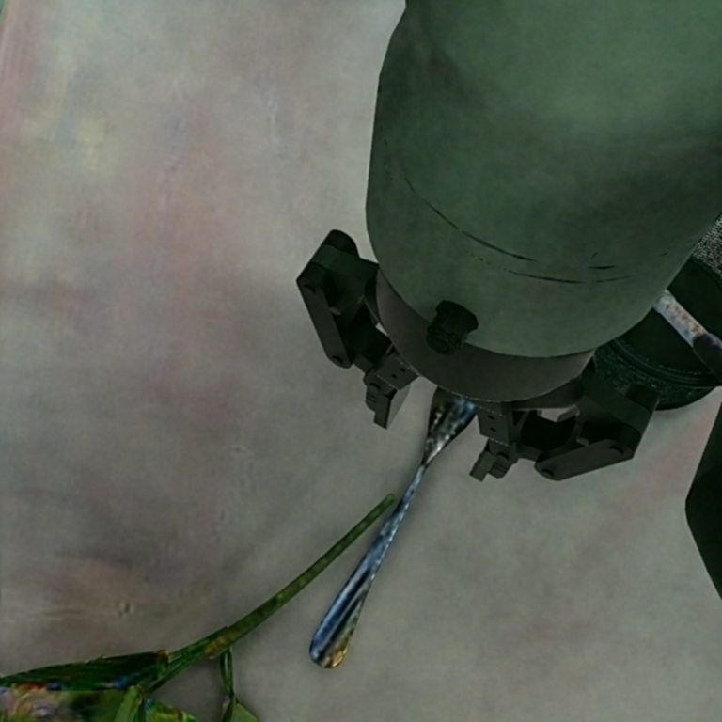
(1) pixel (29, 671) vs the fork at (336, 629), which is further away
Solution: The fork at (336, 629)
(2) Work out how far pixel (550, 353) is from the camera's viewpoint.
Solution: 234 millimetres
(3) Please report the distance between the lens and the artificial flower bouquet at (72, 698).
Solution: 409 millimetres
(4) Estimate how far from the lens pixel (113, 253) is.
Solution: 491 millimetres
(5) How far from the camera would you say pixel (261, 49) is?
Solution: 506 millimetres
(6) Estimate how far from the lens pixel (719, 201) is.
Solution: 192 millimetres
